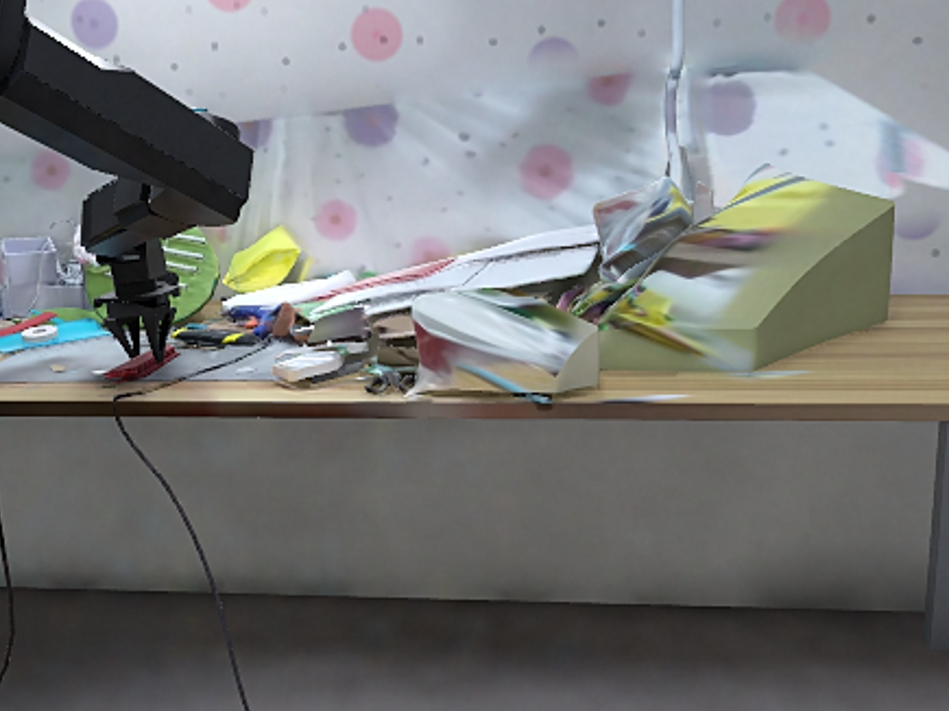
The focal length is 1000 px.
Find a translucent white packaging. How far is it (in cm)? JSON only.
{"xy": [463, 343], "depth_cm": 122.0}
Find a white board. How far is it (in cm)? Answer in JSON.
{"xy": [553, 240], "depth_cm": 158.3}
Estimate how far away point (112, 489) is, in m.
2.183
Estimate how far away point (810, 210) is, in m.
1.461
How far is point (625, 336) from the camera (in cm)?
130.0
